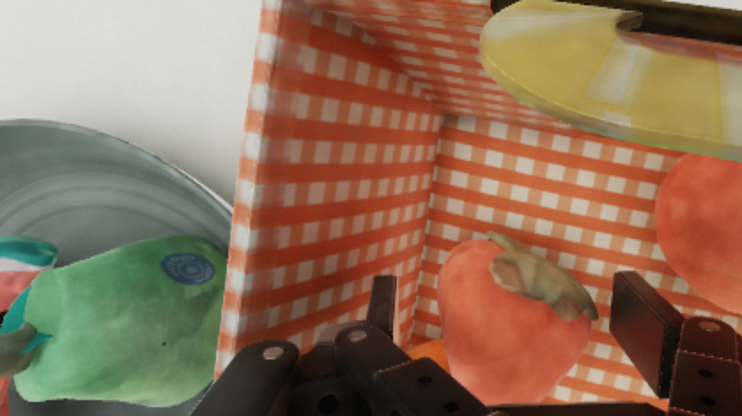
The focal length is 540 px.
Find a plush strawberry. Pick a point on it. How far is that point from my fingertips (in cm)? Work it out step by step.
Where the fingertips would meet: pixel (502, 294), depth ≈ 17.6 cm
Plush strawberry: pixel (517, 335), depth ≈ 14.8 cm
Ahead = object depth − fingertip depth = 14.8 − 17.6 = -2.8 cm
Right of the fingertips ≈ 0.1 cm
Down from the fingertips ≈ 0.7 cm
Distance = √(ahead² + right² + down²) = √((-2.8)² + 0.1² + 0.7²) = 2.9 cm
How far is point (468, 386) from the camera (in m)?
0.151
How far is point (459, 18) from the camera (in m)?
0.112
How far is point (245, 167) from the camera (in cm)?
11.9
